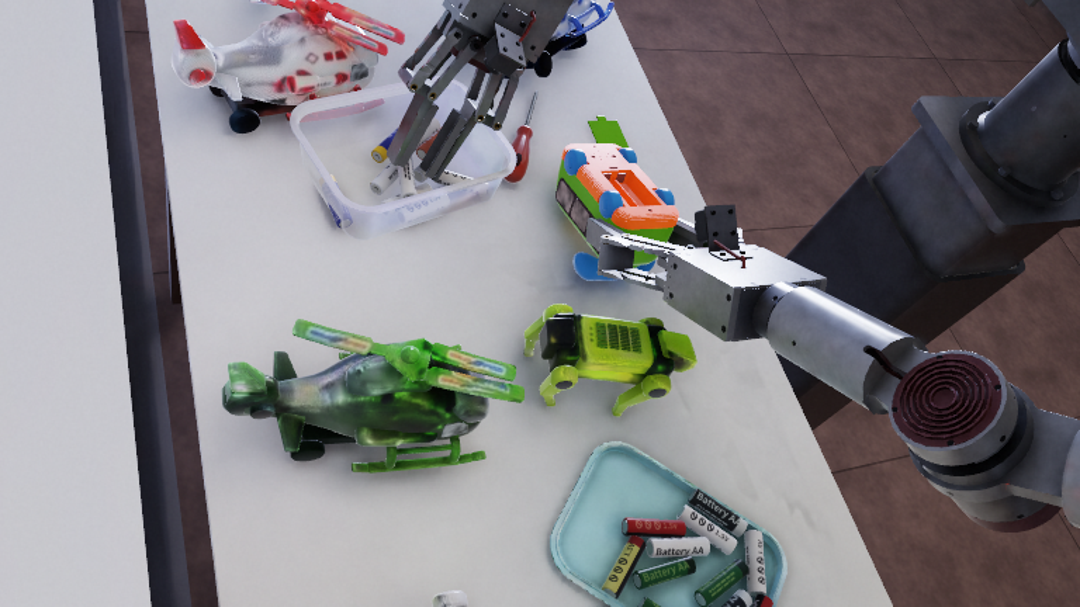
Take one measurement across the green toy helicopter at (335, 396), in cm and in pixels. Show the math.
True span ≈ 17.7 cm
Endpoints: (227, 380), (483, 418)
Span in the image = √((483 - 227)² + (418 - 380)²) = 259 px
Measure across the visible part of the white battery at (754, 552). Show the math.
True span ≈ 5.0 cm
Endpoints: (753, 529), (757, 594)
Span in the image = √((757 - 753)² + (594 - 529)²) = 65 px
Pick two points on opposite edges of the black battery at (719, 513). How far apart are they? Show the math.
True span ≈ 5.1 cm
Endpoints: (691, 494), (745, 531)
Span in the image = √((745 - 691)² + (531 - 494)²) = 65 px
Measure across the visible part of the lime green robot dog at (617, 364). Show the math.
True span ≈ 12.6 cm
Endpoints: (523, 350), (671, 372)
Span in the image = √((671 - 523)² + (372 - 350)²) = 150 px
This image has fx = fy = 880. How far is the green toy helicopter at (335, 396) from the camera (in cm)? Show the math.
Distance = focal length × true span / span in the image = 880 × 17.7 / 259 = 60.1 cm
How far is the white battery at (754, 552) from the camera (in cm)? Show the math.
Distance = focal length × true span / span in the image = 880 × 5.0 / 65 = 67.7 cm
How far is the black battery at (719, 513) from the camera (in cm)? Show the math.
Distance = focal length × true span / span in the image = 880 × 5.1 / 65 = 69.0 cm
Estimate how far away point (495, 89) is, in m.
0.74
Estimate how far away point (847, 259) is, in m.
1.03
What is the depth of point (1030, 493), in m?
0.47
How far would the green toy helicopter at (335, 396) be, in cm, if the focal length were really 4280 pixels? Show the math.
Distance = focal length × true span / span in the image = 4280 × 17.7 / 259 = 292.5 cm
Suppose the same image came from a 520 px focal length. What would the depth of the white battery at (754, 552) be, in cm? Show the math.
Distance = focal length × true span / span in the image = 520 × 5.0 / 65 = 40.0 cm
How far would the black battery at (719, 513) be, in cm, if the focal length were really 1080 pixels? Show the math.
Distance = focal length × true span / span in the image = 1080 × 5.1 / 65 = 84.7 cm
